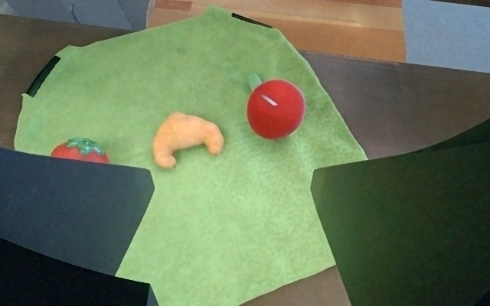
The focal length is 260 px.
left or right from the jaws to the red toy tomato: right
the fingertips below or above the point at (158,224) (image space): above
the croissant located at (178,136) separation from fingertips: 11.9 centimetres
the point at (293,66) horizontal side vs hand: right
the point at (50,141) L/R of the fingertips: left
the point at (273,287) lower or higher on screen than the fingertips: lower
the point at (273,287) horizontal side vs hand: right
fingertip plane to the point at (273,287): 1.7 centimetres
